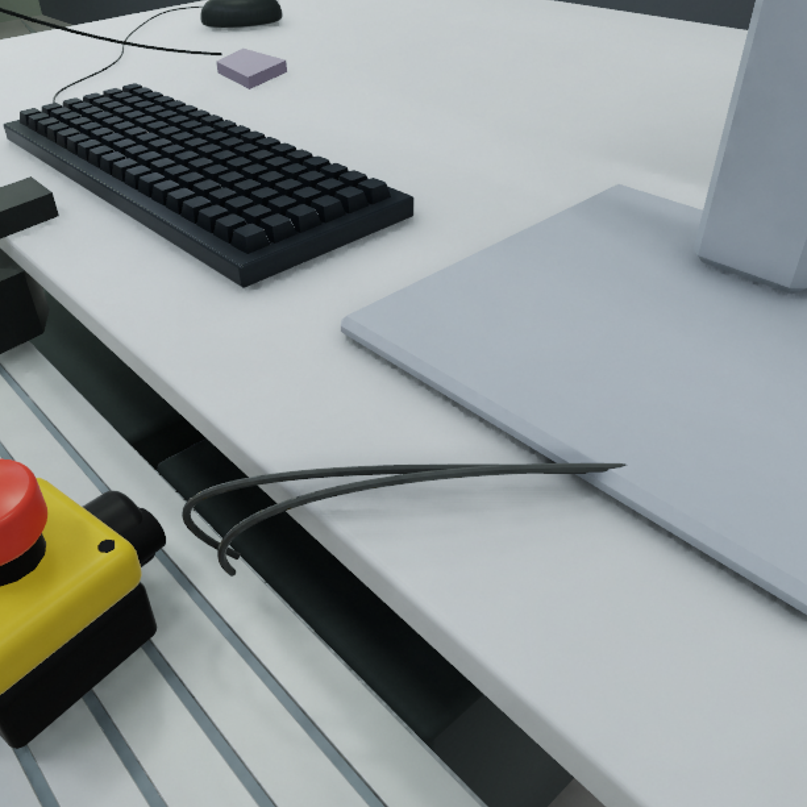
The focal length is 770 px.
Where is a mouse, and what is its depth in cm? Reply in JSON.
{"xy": [223, 8], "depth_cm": 94.9}
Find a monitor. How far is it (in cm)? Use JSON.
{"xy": [782, 389], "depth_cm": 32.5}
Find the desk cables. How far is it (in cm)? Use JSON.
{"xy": [203, 536], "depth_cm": 33.3}
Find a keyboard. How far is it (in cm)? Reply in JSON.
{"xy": [150, 140], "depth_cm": 57.7}
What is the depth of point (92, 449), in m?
0.45
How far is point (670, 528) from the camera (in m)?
0.28
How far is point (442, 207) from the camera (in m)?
0.52
